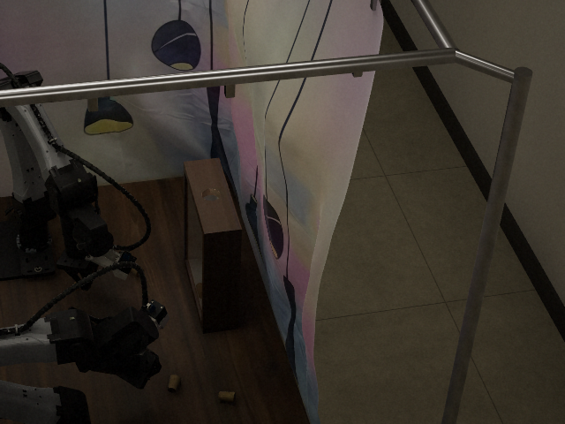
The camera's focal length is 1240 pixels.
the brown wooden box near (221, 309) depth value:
2.48m.
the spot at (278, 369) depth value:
2.45m.
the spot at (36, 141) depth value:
2.37m.
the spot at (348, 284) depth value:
3.71m.
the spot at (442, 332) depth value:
3.58m.
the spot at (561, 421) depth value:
3.35m.
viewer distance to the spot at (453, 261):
3.81m.
